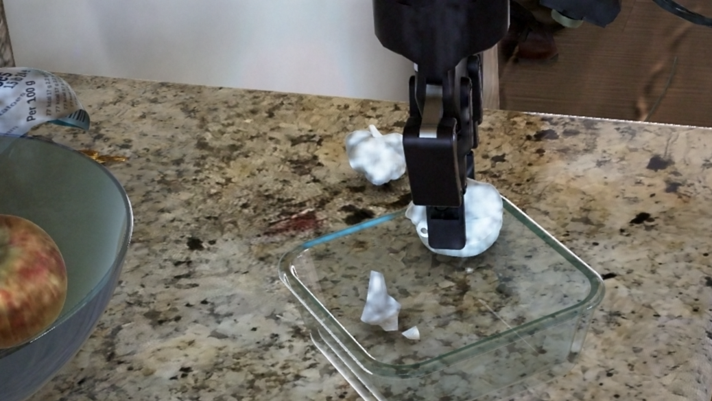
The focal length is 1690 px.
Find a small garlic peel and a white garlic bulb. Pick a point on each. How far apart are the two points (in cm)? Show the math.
Small garlic peel: pixel (372, 313), depth ≈ 109.5 cm
White garlic bulb: pixel (382, 165), depth ≈ 122.7 cm
Gap across the image ≈ 10.8 cm
Depth gap = 122.7 − 109.5 = 13.2 cm
Total distance = √(gap across the image² + depth gap²) = √(10.8² + 13.2²) = 17.1 cm
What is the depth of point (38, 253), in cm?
104.1
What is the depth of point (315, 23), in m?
2.245
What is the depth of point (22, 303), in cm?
103.0
